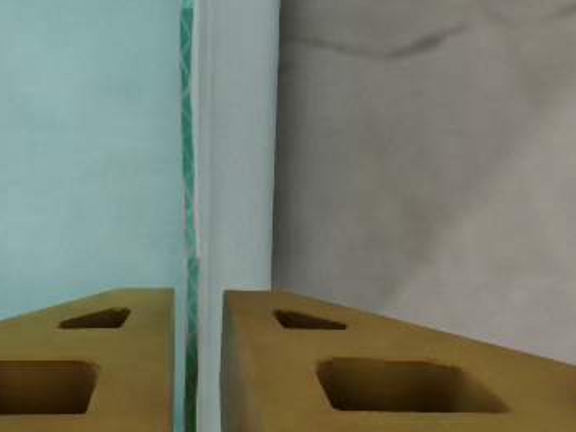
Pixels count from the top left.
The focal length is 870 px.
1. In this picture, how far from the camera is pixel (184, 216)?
About 6.2 centimeters.
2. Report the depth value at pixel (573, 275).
About 14.7 centimeters.
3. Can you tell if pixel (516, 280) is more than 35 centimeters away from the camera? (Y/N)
N.
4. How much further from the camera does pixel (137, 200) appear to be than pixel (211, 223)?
About 4.1 centimeters.
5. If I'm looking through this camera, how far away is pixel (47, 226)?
About 15.6 centimeters.
